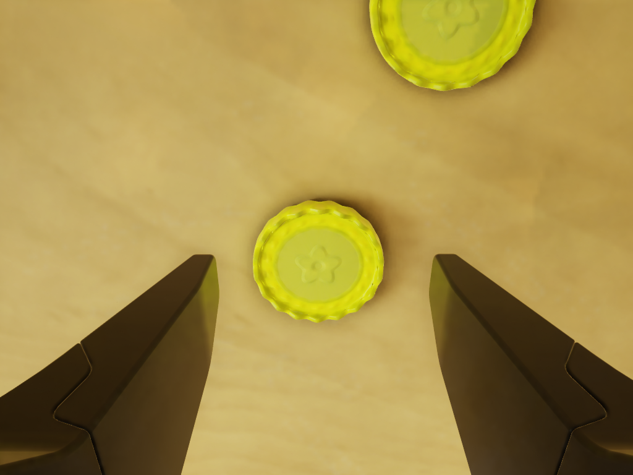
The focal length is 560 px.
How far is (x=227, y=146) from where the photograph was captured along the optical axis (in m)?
0.13

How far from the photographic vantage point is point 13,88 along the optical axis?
0.397ft

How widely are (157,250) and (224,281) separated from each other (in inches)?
0.73

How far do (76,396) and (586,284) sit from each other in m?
0.13

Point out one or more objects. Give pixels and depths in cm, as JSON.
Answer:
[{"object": "yellow disc", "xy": [303, 269], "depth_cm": 13.7}]

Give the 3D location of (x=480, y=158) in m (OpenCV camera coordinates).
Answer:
(0.038, -0.018, 0.129)

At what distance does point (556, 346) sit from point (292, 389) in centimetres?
9.9

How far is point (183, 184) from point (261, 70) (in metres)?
0.03

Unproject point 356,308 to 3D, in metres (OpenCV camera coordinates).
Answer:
(0.010, 0.018, 0.140)

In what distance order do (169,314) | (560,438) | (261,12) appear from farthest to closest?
1. (261,12)
2. (169,314)
3. (560,438)

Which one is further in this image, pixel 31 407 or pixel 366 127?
pixel 366 127

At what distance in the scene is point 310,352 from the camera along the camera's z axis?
15.5cm

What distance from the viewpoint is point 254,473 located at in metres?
0.18

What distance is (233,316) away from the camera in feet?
0.49

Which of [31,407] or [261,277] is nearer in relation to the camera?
[31,407]

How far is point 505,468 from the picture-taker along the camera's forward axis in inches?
3.04

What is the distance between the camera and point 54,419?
0.06m

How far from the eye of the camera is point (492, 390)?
0.262 ft
